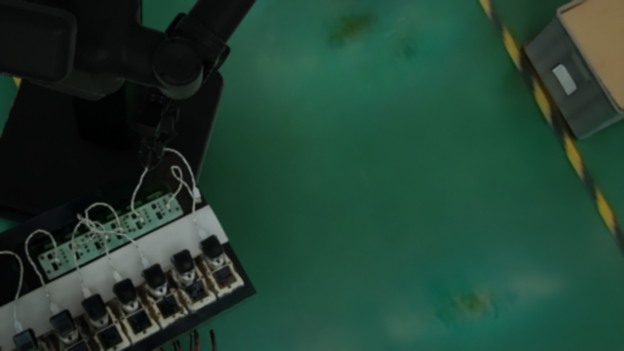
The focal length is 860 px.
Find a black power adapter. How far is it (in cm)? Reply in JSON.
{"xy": [212, 251], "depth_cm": 188.1}
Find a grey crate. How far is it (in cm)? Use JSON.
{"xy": [558, 46], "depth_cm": 294.6}
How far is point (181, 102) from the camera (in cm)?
257.0
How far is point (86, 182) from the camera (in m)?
2.448
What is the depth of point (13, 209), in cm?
240.4
